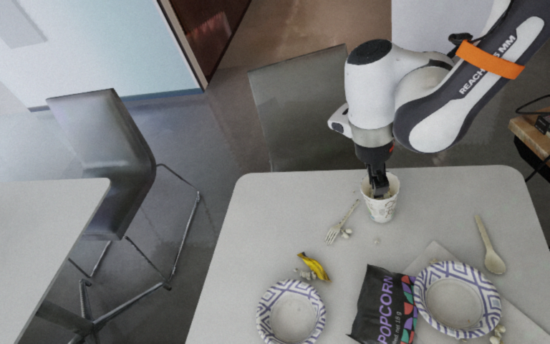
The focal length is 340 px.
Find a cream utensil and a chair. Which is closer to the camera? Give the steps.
Cream utensil: at (336, 228), depth ≈ 85.6 cm
Chair: at (87, 131), depth ≈ 170.3 cm
Depths: 85.6 < 170.3
Answer: cream utensil
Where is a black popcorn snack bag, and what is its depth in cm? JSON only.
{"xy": [374, 318], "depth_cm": 66.9}
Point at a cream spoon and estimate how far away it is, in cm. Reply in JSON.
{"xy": [493, 259], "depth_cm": 72.3}
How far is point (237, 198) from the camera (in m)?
1.025
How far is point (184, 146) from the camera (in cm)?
246.7
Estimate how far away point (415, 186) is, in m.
0.893
